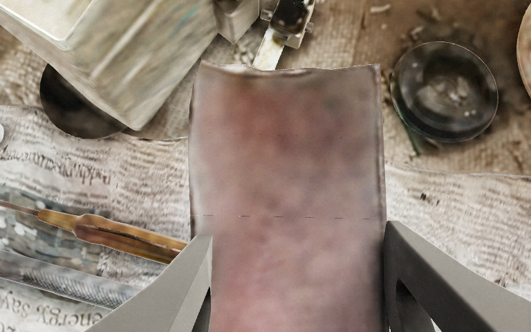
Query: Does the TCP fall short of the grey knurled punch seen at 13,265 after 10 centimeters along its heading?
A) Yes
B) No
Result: B
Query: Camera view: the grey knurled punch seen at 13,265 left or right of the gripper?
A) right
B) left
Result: B
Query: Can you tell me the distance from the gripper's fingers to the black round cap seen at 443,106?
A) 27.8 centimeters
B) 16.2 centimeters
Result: B
